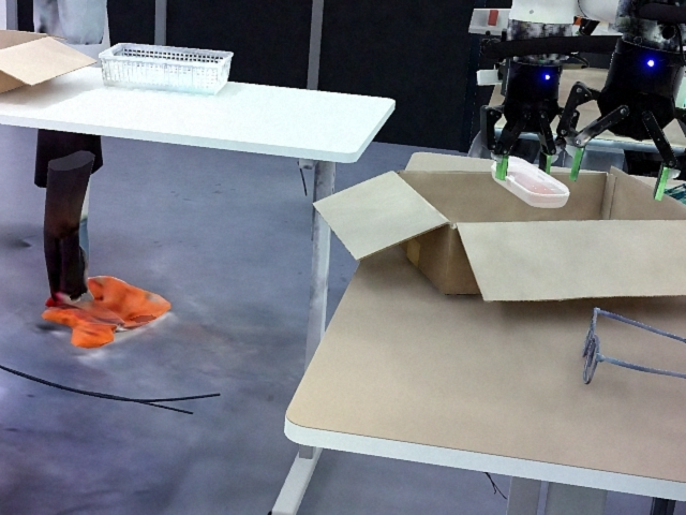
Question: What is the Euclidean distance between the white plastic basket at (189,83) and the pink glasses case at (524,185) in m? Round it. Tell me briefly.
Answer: Roughly 1.3 m in a straight line.

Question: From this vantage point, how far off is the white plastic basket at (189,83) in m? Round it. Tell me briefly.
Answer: 2.6 m.

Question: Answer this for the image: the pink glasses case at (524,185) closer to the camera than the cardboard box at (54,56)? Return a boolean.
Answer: True

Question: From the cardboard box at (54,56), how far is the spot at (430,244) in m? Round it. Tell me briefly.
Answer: Looks like 1.3 m.

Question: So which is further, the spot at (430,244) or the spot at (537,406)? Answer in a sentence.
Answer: It's the spot at (430,244).

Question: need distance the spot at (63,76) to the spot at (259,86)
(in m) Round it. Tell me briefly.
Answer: Close to 0.5 m.

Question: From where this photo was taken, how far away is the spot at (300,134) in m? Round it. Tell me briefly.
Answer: 2.3 m.

